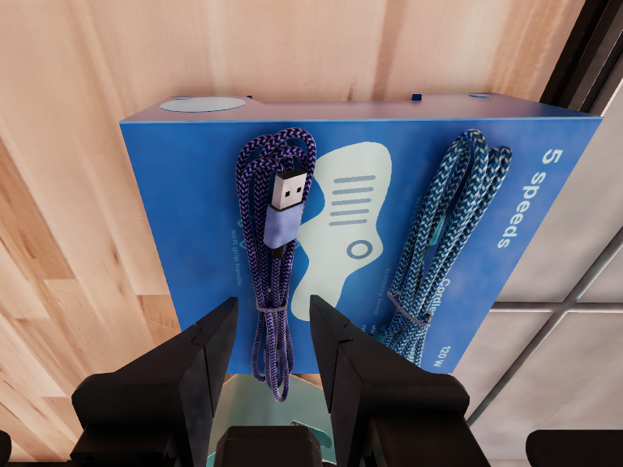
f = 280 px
does the spot at x=349, y=329 sit closer to the lens than the spot at x=216, y=76 does yes
What distance is there between the spot at x=203, y=84 and the spot at x=337, y=302? Best guess: 14.3 cm.
Is the separation between the spot at x=464, y=97 and the camera under 8 cm? no
Find the distance between the spot at x=203, y=84 and the camera. The camera is 15.2 cm from the spot at x=203, y=84.
What's the camera depth reading for the spot at x=62, y=159? Looks like 16.3 cm.
How far is the spot at x=568, y=89 from me, looking through this camera? Looks like 16.5 cm.
how far away is the spot at x=337, y=302 from the camera in this shot Around 16.4 cm.
